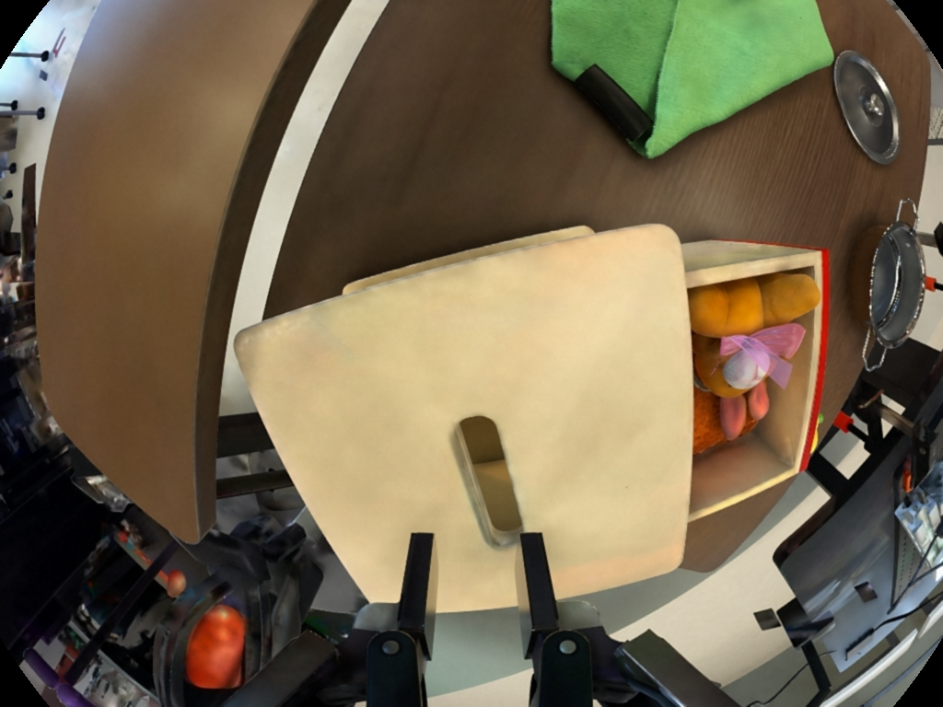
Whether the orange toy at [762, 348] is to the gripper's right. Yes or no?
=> yes
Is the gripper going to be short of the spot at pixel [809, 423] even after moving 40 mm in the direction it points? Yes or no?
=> no
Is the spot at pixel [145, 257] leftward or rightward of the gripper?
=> Left, as far as I can tell.
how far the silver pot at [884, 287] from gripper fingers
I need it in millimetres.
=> The gap is 371 mm.
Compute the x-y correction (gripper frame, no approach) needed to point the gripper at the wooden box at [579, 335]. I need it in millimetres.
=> It's 29 mm right and 71 mm up in the gripper's frame.
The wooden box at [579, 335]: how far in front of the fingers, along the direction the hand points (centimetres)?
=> 1.6 cm more.
